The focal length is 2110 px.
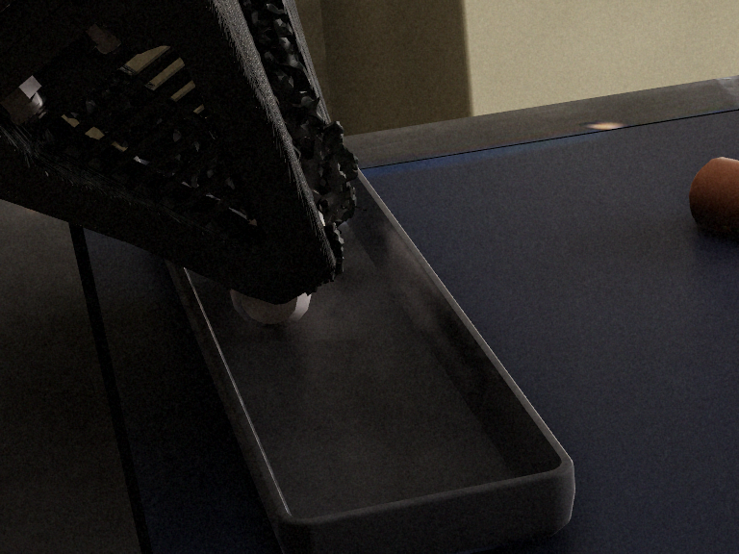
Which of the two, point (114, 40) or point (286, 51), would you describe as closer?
point (114, 40)

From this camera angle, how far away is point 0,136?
38.4 cm

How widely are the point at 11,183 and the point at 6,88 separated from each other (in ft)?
0.069

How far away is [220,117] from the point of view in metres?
0.387

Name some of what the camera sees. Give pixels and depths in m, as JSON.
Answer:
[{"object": "small silver cylinder", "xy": [265, 313], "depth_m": 0.413}]

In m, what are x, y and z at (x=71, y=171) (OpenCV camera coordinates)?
(-0.056, -0.020, 0.394)

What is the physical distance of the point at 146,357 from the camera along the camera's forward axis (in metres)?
0.417

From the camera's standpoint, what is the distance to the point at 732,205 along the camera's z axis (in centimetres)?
44.1

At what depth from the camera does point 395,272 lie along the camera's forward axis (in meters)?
0.433

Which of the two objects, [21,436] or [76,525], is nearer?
[76,525]

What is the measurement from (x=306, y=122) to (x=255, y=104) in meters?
0.047

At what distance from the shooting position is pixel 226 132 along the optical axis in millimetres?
390

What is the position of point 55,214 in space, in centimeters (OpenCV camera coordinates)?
(-5.9, -1.2, 39.7)

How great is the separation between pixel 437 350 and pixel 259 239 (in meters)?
0.041

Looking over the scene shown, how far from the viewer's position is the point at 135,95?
0.435 meters

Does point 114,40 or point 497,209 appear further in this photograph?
point 497,209

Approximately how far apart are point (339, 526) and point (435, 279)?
9.3cm

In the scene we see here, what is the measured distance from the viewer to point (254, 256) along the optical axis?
0.406 meters
